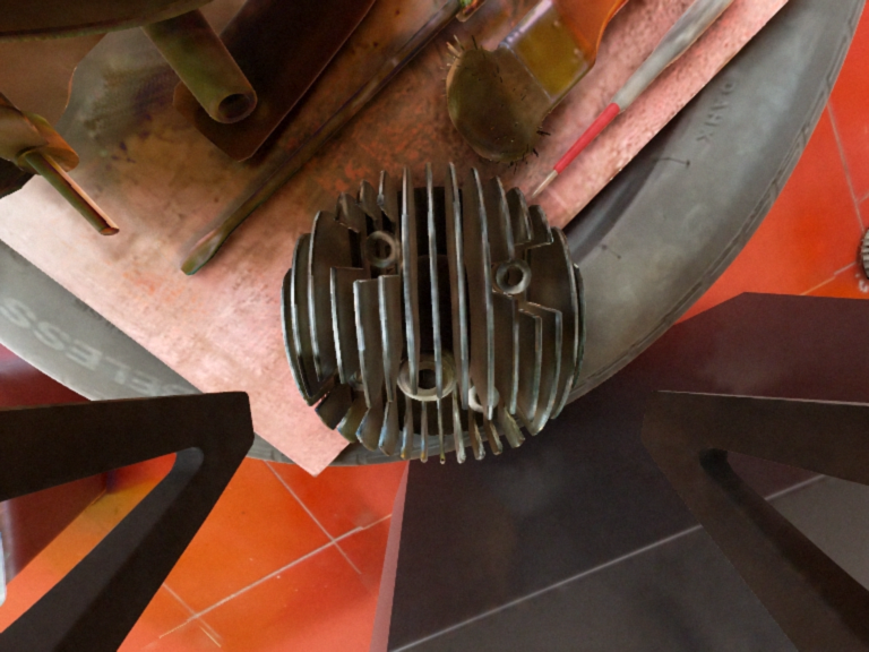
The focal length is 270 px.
left or right from the fingertips to the paint brush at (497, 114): right
lateral and vertical TCP move to the flat screwdriver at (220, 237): left 11 cm, up 5 cm
the spot at (613, 619) left/right from fingers: right 11 cm
claw alignment to the spot at (643, 271): right 12 cm, up 4 cm
Cam view up-or-down from the tool axis for the paint brush: up
offset to the spot at (648, 204), gripper frame: right 12 cm, up 8 cm, forward 11 cm
gripper-frame up/down to the spot at (613, 619): down 18 cm
